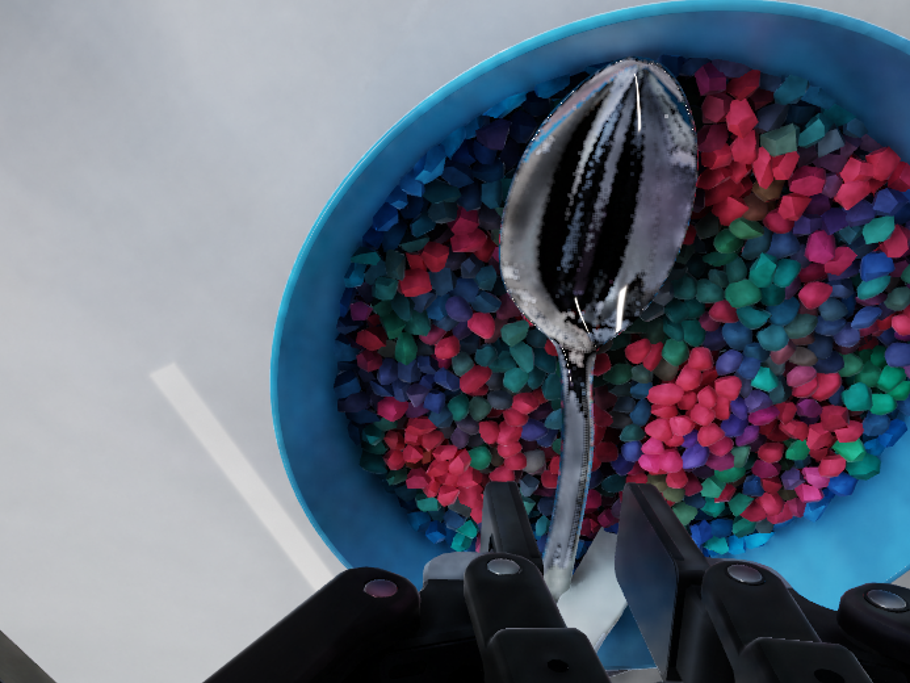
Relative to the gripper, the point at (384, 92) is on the left.
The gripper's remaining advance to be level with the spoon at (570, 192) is 3.8 cm.
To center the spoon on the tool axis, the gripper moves 0.4 cm right and 6.6 cm up.
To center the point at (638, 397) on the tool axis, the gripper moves 2.9 cm right and 1.2 cm up.
